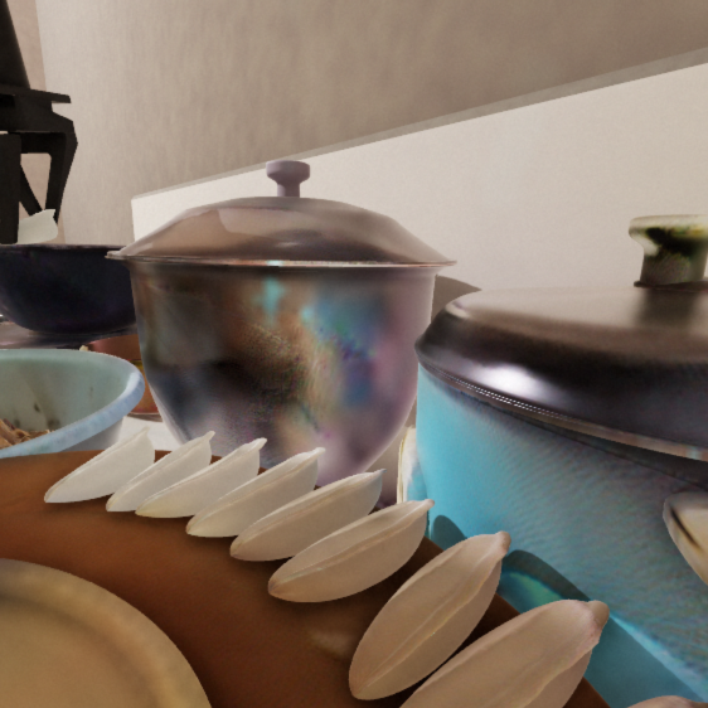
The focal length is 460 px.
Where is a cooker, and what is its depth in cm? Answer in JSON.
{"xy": [667, 336], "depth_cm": 14.4}
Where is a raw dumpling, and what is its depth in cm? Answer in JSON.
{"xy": [38, 228], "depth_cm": 35.6}
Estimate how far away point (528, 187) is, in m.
0.469
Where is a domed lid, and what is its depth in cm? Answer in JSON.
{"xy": [379, 242], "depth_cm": 37.0}
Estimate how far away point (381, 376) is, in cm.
39.1
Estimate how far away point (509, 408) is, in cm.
16.0
